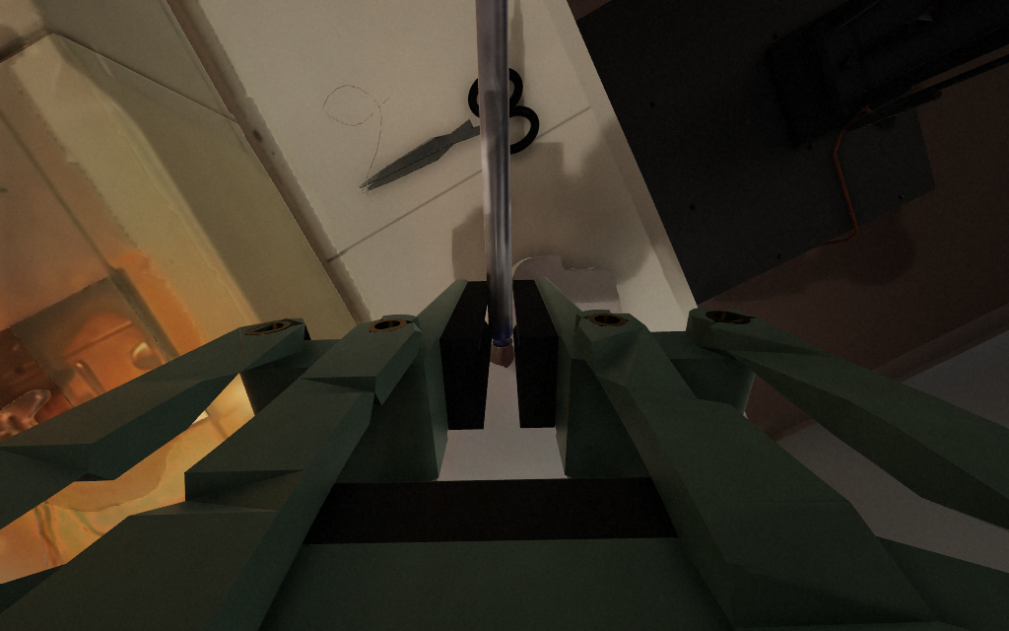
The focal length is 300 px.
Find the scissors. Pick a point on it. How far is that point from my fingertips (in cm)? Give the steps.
Where the fingertips would meet: at (501, 311), depth ≈ 10.5 cm
Scissors: at (448, 140), depth ≈ 17.3 cm
Ahead = object depth − fingertip depth = 17.3 − 10.5 = 6.8 cm
Right of the fingertips ≈ -3.1 cm
Down from the fingertips ≈ -10.0 cm
Straight-line distance = √(ahead² + right² + down²) = √(6.8² + (-3.1)² + (-10.0)²) = 12.5 cm
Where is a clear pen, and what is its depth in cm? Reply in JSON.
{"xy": [492, 135], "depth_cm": 8.2}
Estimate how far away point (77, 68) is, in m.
0.10
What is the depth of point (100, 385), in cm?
12.0
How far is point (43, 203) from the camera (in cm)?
10.7
